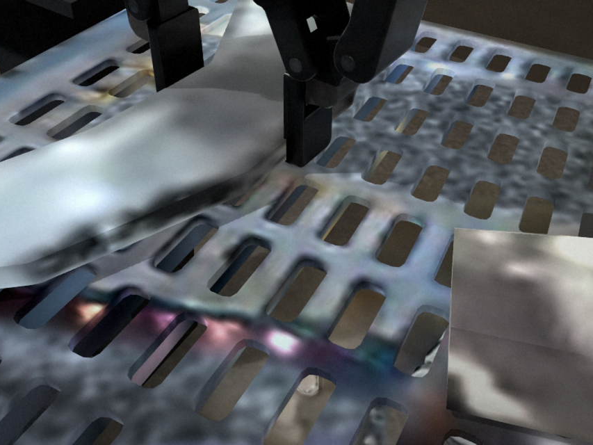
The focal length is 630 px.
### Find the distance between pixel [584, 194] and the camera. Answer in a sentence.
From the viewpoint of this photo, pixel [584, 194] is 8.8 inches away.

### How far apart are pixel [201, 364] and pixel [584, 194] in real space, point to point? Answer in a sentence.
The estimated distance from pixel [584, 194] to pixel [201, 364] is 5.8 inches.

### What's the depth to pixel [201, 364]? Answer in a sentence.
Measured from the camera, pixel [201, 364] is 6.5 inches away.

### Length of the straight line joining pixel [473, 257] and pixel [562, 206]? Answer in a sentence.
The vector from pixel [473, 257] to pixel [562, 206] has a length of 3.3 inches.

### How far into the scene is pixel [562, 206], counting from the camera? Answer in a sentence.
As far as I can tell, pixel [562, 206] is 8.6 inches from the camera.

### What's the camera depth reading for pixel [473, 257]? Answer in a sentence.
Seen from the camera, pixel [473, 257] lies at a depth of 6.0 inches.

